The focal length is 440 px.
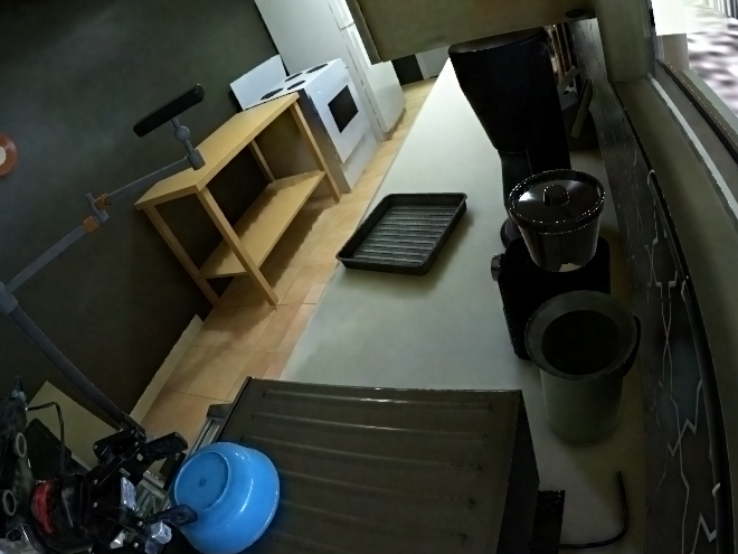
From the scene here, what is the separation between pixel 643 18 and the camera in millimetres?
451

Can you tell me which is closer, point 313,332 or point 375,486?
point 375,486

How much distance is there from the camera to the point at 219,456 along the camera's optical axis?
364 mm

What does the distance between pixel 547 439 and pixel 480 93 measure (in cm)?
52.4

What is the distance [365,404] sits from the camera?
1.316 ft

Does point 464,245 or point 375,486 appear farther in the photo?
point 464,245

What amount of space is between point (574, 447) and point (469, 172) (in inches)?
32.39

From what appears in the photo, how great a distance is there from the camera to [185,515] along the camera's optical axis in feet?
0.99

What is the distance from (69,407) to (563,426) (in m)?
1.55

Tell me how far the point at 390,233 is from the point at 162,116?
0.59 m

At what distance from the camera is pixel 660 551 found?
296 mm

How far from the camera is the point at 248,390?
0.47 meters

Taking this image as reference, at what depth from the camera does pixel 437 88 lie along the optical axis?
6.016ft

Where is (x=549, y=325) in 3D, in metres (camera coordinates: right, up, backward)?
(0.216, -0.059, -0.499)

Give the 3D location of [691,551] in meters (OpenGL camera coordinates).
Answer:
(0.213, -0.186, -0.201)

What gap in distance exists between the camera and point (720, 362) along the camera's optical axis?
0.695 feet

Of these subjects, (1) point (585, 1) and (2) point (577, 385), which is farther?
(1) point (585, 1)
